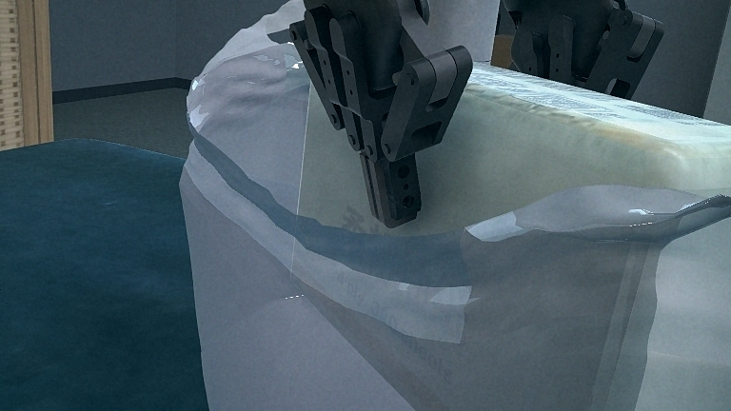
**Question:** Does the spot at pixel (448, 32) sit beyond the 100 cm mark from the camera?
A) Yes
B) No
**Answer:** B)

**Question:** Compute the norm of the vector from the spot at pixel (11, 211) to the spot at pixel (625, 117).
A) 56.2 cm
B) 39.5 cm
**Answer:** A)

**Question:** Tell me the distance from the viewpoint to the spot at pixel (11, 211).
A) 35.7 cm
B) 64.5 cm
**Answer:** B)

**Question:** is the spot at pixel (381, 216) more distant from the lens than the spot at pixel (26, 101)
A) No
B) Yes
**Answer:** A)

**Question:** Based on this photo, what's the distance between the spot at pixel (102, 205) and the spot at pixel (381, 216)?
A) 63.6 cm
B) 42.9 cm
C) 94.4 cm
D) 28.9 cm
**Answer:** B)

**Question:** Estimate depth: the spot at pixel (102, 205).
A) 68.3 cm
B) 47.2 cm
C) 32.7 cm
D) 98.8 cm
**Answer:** A)

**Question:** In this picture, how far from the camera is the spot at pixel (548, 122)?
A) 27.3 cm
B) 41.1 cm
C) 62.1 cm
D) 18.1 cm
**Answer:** A)

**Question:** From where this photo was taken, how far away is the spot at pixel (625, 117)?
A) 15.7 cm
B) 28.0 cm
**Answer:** B)

